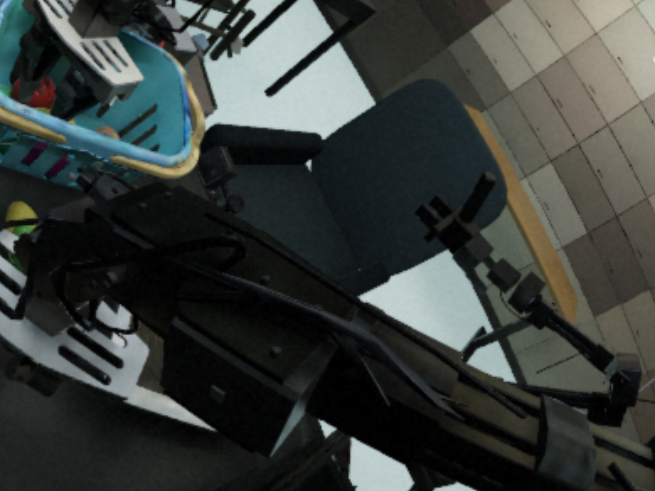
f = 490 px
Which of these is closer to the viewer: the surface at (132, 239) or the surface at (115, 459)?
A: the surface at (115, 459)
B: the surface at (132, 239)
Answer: B
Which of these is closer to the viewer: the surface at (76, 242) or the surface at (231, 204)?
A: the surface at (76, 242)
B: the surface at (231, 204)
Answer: A
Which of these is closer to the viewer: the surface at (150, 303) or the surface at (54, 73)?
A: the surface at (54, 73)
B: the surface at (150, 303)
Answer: B
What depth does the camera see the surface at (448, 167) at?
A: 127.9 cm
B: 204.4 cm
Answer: A
